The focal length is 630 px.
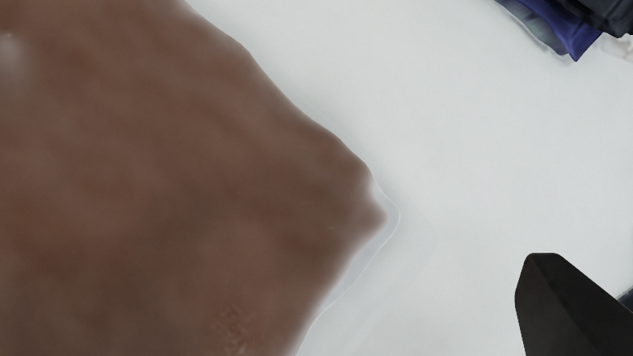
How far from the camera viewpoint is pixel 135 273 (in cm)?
25.4

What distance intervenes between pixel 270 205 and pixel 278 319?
51mm

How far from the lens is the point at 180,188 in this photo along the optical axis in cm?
26.3

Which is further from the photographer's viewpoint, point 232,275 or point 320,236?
point 320,236

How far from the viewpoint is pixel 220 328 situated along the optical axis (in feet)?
0.881

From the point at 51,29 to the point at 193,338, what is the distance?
140 millimetres

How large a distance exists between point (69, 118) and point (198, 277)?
84mm

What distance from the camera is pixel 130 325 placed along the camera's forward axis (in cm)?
25.4

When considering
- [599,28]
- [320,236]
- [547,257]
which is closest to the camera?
[547,257]

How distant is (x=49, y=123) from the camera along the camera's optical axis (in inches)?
9.69

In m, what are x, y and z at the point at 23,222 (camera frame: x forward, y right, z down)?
(0.239, -0.114, 0.017)

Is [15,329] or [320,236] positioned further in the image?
[320,236]

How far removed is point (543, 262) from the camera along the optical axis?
89 millimetres

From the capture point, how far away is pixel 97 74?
0.253 m

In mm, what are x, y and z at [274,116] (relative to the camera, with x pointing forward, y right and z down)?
(293, -20, -29)

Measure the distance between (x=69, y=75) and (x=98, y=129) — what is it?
0.99 inches

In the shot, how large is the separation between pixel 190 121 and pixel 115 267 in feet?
0.224

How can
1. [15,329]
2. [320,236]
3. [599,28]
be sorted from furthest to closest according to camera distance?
[599,28] > [320,236] > [15,329]

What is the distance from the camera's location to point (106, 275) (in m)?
0.250

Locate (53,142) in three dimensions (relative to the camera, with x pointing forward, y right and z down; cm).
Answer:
(24.6, -10.5, -1.4)

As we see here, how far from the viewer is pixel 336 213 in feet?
0.984

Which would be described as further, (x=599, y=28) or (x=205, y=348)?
(x=599, y=28)
